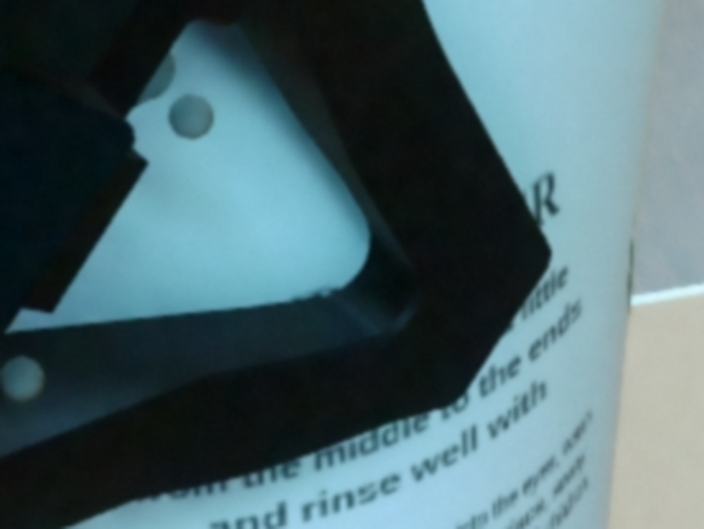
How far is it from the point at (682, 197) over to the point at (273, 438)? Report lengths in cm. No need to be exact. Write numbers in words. fifty centimetres
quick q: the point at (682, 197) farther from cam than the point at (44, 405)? yes
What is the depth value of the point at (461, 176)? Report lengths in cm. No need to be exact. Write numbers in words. forty-eight centimetres
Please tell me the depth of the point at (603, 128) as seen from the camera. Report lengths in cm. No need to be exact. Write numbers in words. fifty-one centimetres
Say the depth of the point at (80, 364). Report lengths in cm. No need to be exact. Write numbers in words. forty-seven centimetres
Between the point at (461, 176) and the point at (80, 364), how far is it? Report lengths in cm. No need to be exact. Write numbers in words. three centimetres
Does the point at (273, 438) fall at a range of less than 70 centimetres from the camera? yes
